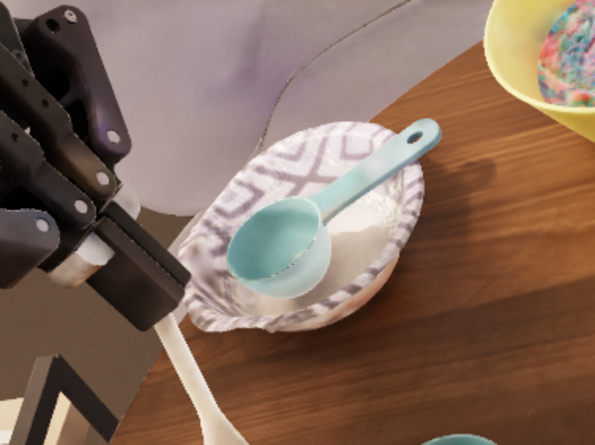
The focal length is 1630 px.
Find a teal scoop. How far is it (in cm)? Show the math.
Pixel: (295, 246)
Opposite edges: (247, 286), (406, 127)
Apparent size = sqrt((406 - 247)^2 + (286 - 127)^2) = 225 px
True size: about 12.2 cm
Distance = focal length * true size / apparent size = 1630 * 12.2 / 225 = 88.4 cm
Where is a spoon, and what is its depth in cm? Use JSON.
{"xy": [172, 335], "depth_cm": 53.7}
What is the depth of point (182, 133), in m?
2.180
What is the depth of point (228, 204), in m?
0.929
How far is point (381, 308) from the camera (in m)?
0.856
